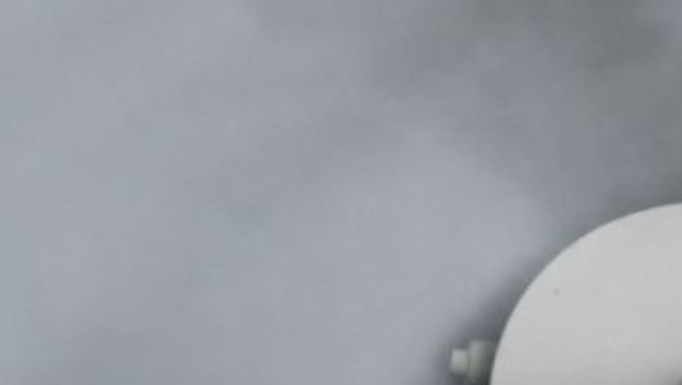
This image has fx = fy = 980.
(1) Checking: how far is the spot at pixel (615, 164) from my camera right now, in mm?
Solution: 254 millimeters
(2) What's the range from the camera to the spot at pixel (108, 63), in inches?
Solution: 11.4 inches
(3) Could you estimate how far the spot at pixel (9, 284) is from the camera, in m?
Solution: 0.256 meters
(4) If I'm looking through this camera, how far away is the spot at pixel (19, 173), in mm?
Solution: 273 millimeters
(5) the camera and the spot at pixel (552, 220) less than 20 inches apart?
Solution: yes
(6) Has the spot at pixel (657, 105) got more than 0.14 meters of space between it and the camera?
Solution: yes
